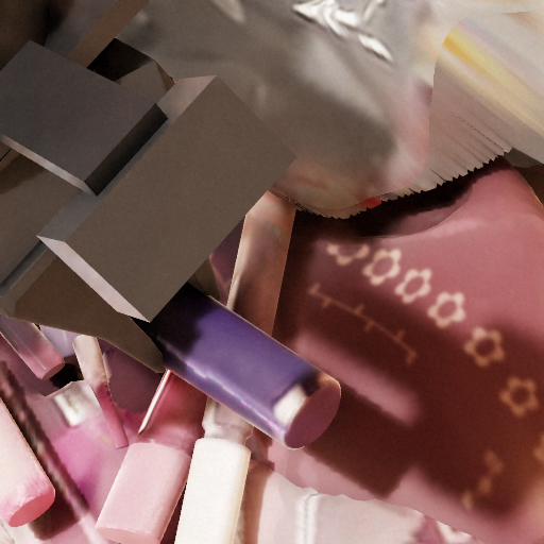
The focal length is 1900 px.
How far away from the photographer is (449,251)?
512 millimetres

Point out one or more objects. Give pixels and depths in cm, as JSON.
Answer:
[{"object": "small slender cosmetic", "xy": [88, 346], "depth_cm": 51.7}]

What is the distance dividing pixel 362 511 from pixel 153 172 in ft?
0.560

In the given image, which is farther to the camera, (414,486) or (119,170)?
(414,486)

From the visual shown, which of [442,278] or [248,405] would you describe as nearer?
[248,405]

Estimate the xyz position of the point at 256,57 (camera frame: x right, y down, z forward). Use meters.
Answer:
(-0.004, -0.058, 0.514)

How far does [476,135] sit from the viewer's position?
50.8cm

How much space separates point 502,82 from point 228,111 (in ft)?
0.558

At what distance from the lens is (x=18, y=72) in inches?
15.06

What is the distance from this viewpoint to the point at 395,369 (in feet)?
1.642

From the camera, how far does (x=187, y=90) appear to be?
0.360 meters

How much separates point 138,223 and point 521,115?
190mm

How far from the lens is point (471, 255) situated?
1.673ft

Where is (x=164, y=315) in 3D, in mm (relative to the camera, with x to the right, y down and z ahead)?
(-27, 11, 479)

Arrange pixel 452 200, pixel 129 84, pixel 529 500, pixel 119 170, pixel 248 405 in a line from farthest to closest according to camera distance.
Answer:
pixel 452 200 > pixel 529 500 > pixel 248 405 > pixel 129 84 > pixel 119 170

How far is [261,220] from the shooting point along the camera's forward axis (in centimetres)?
51.4

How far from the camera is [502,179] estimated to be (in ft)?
1.697

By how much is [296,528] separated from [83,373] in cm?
7.4
